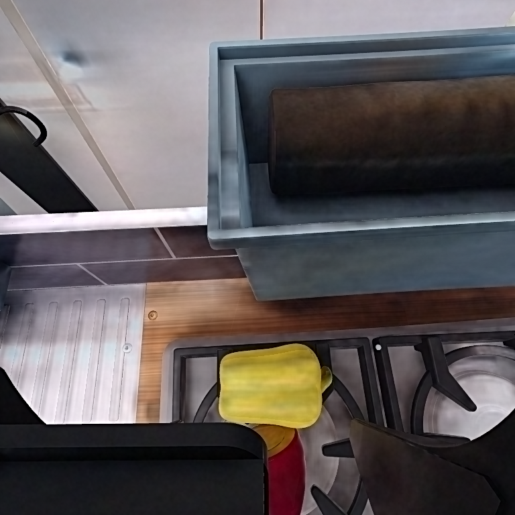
the soil roll at (x=421, y=150) forward offset from fingertips along the gripper's pointing direction - 2 inches
end effector approach distance the surface at (x=349, y=338) - 3 inches
claw tip to the surface at (x=37, y=379) distance - 7 inches
gripper approach offset of the surface at (x=334, y=165) - 2 inches
lateral gap from the jaws to the soil roll at (x=421, y=150) - Right: 3 inches
